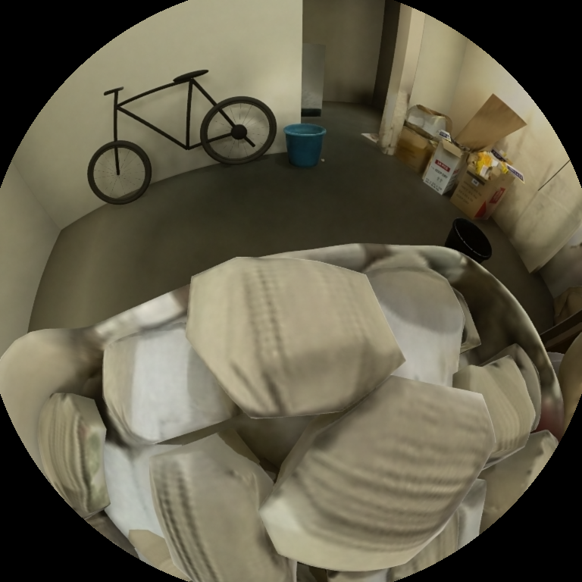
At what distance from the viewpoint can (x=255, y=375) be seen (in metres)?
0.087

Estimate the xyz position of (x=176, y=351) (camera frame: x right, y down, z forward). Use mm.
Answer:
(-91, 48, 149)

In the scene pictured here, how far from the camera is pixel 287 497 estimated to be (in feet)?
0.212

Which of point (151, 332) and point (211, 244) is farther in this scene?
point (211, 244)

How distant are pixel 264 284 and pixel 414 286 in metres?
0.124

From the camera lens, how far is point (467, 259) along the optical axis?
0.161 metres

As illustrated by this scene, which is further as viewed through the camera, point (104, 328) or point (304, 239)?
point (304, 239)

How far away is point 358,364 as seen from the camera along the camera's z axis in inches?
3.71

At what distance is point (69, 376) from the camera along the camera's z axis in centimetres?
11.2

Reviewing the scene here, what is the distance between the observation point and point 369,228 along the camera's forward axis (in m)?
1.102

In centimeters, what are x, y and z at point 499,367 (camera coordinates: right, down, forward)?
(18.2, 6.7, 11.3)

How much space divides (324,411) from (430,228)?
1.441 metres

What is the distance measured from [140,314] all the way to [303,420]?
0.177 metres

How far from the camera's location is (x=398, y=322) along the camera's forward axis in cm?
14.6

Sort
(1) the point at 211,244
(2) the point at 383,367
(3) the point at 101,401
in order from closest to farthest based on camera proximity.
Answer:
(2) the point at 383,367, (3) the point at 101,401, (1) the point at 211,244

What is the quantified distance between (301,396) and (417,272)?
145 millimetres

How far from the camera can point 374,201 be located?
48.40 inches

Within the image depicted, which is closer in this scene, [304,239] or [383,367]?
[383,367]

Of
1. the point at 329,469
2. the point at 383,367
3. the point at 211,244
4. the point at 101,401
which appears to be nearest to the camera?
the point at 329,469

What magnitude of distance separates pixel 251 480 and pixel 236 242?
1.063m

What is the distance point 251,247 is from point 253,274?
0.952 m

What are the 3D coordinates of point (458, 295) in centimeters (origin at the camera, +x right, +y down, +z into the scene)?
(17.9, 0.5, 17.7)

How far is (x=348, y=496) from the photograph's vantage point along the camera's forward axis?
59mm
